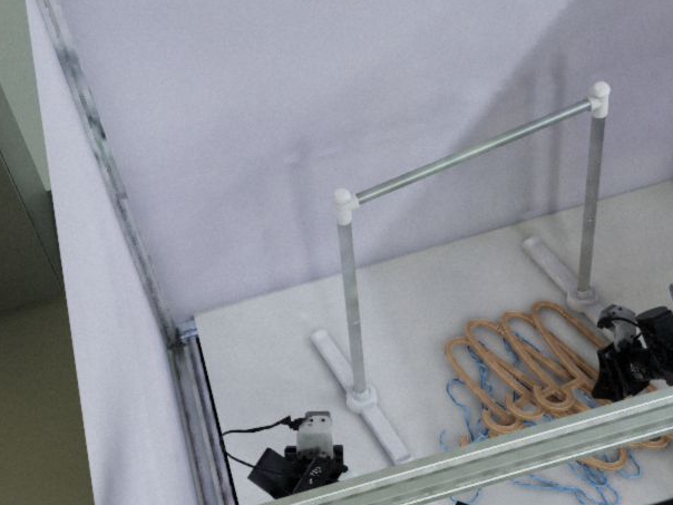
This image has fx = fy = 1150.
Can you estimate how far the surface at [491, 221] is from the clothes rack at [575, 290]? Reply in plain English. As the crow flies, the clothes rack at [575, 290] to the surface at [491, 221] is 0.8 feet.
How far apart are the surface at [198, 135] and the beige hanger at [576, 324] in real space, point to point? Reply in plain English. Measured point to point, the surface at [198, 135] and the beige hanger at [576, 324] are 2.7 feet apart.
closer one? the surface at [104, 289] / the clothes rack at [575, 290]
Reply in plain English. In the depth comparison of the surface at [104, 289] and the clothes rack at [575, 290], the closer one is the surface at [104, 289].
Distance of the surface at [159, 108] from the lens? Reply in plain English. The depth of the surface at [159, 108] is 6.7 feet.
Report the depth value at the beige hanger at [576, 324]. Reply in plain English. The camera depth at the beige hanger at [576, 324] is 7.6 feet.
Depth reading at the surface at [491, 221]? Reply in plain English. The surface at [491, 221] is at a depth of 8.2 feet.
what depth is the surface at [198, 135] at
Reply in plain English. The surface at [198, 135] sits 6.9 feet from the camera.
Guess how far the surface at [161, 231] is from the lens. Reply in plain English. The depth of the surface at [161, 231] is 7.4 feet.
